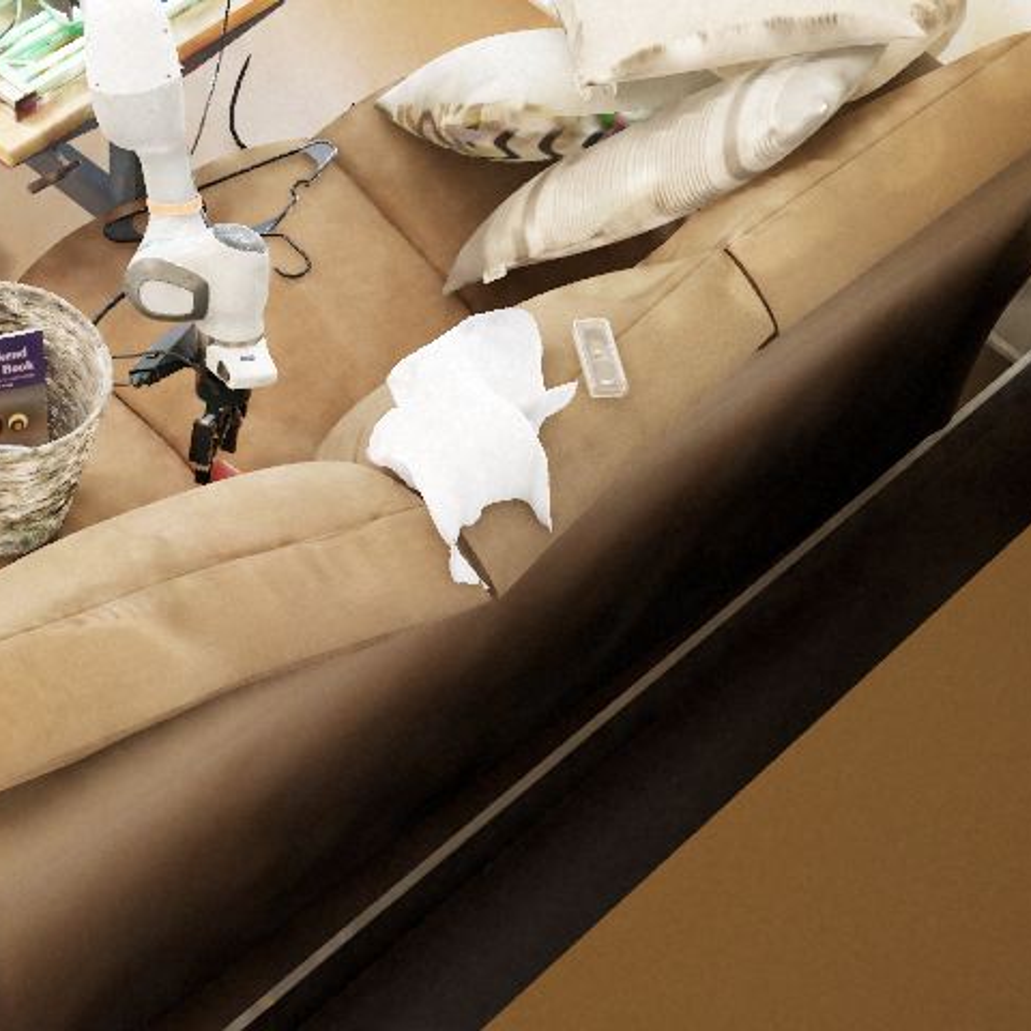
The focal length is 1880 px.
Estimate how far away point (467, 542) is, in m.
2.084
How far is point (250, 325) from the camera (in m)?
2.376
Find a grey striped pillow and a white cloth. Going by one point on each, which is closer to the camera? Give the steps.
Grey striped pillow: at (647, 170), depth ~ 260.7 cm
White cloth: at (492, 381), depth ~ 217.9 cm
Comparison: 217.9 < 260.7
Closer: white cloth
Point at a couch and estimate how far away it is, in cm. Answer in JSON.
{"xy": [26, 654], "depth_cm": 183.0}
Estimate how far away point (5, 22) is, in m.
2.686
